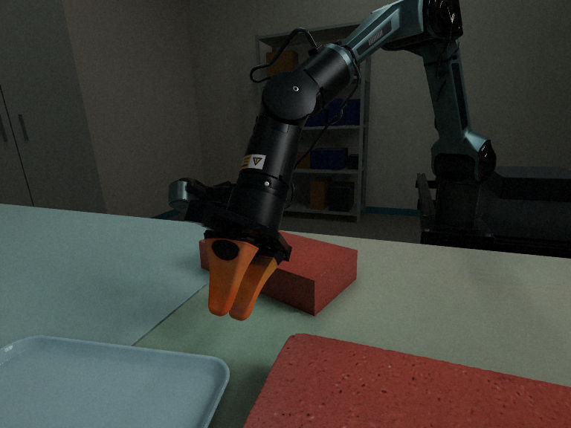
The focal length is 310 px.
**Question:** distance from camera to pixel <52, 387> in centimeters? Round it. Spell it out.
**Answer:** Twenty-nine centimetres

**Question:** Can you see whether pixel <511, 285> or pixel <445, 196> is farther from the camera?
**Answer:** Pixel <445, 196>

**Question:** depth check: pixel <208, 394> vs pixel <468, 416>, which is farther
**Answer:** Pixel <208, 394>

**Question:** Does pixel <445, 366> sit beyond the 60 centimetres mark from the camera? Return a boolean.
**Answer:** False

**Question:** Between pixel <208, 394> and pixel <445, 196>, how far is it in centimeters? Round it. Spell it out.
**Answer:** Fifty-three centimetres

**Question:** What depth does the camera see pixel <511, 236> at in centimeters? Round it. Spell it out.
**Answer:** Sixty-six centimetres

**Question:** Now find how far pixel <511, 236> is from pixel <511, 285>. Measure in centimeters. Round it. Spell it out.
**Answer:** Twenty-seven centimetres

